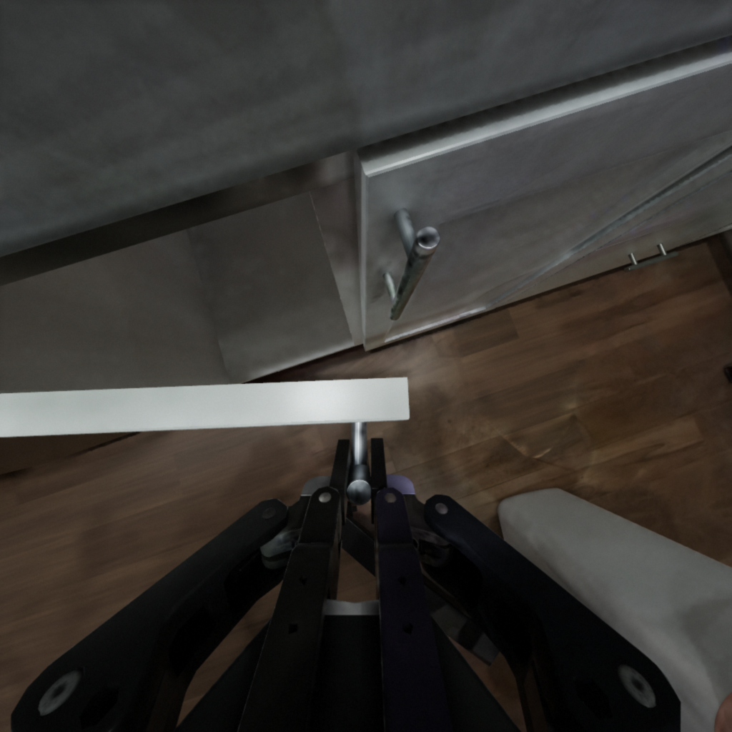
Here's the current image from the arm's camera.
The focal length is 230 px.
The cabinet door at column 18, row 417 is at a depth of 9.8 centimetres.
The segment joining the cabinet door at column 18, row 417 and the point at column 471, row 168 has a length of 24.5 centimetres.
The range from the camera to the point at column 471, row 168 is 12.3 centimetres.
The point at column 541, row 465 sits 78.6 centimetres from the camera.
